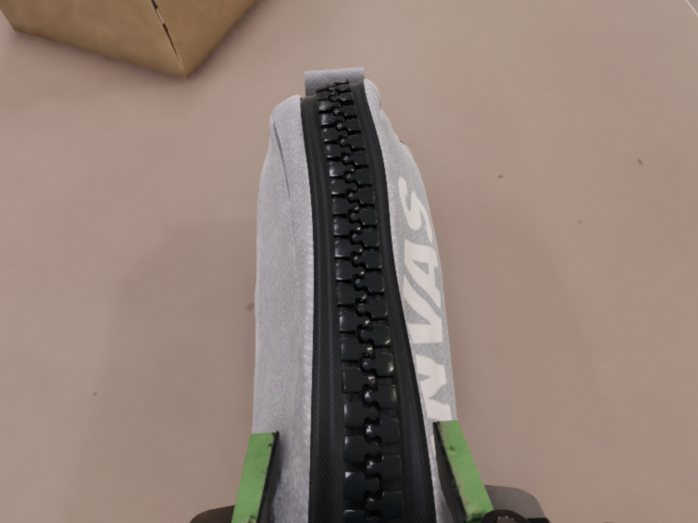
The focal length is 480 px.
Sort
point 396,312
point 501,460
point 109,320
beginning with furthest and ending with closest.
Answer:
point 109,320
point 501,460
point 396,312

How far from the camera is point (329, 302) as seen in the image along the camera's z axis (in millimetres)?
141

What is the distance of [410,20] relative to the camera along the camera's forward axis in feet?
1.255

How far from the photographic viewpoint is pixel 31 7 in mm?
367

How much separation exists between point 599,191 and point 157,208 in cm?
27.3

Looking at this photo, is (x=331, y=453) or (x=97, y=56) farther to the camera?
(x=97, y=56)

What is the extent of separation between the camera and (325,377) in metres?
0.129

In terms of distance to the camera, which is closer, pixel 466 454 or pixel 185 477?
pixel 466 454

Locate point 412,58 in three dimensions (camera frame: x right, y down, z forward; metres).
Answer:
(0.048, -0.153, 0.360)

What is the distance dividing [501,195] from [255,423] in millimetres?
197

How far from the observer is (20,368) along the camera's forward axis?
0.841ft

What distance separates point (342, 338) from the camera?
0.134 metres

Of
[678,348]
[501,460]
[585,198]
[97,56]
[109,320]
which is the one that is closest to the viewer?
[501,460]

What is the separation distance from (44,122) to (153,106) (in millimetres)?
81

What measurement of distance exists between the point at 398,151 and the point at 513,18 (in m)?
0.245

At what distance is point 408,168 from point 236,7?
26.3 cm

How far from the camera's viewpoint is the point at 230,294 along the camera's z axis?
272 mm

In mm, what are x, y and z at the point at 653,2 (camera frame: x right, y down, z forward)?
(238, -203, 377)

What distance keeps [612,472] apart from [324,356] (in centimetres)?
16.5

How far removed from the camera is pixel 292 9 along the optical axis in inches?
15.69

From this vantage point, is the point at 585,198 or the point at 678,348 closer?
the point at 678,348

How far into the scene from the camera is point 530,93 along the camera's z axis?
1.101ft

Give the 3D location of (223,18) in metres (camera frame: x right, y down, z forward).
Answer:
(-0.100, -0.193, 0.375)
